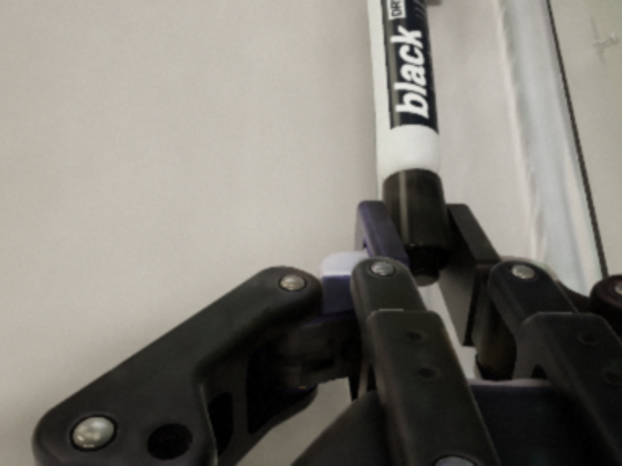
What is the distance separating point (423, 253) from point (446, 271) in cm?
1.2

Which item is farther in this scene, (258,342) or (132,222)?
(132,222)

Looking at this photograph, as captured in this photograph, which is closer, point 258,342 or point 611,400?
point 611,400

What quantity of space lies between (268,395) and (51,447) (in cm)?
5.1

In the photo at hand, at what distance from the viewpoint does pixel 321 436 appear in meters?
0.086

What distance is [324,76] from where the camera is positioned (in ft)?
0.699

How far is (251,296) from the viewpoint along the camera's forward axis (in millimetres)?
111

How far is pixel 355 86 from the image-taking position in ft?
0.737

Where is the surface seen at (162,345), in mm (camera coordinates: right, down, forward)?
(-23, 18, 96)

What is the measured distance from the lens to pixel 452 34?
0.260m

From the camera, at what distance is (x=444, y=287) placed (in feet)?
0.527

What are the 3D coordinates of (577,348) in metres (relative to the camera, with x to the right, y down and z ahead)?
(0.040, 0.017, 0.093)

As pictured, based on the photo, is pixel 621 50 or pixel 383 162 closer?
pixel 383 162

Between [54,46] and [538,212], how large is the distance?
150mm

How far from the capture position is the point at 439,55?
0.258 meters

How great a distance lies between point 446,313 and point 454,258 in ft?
0.194

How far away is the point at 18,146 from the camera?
0.127m
